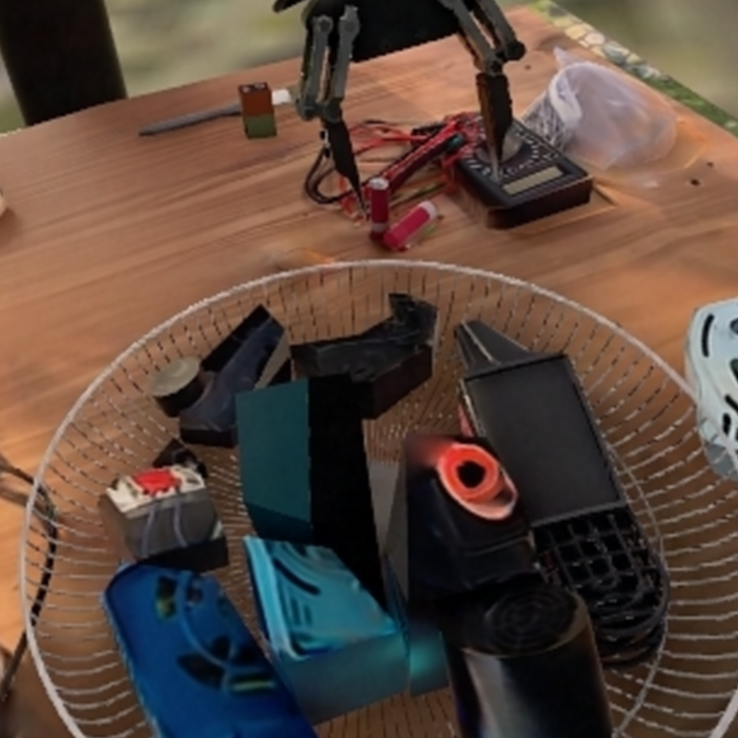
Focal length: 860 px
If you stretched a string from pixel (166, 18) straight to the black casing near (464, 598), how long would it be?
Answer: Approximately 207.9 centimetres
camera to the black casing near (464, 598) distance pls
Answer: Approximately 36.4 centimetres
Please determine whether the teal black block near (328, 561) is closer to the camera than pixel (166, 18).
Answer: Yes
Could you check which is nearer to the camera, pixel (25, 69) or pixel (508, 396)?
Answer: Pixel (508, 396)
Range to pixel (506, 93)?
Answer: Approximately 45.2 centimetres
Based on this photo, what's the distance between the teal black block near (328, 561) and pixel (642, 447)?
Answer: Approximately 20.1 centimetres
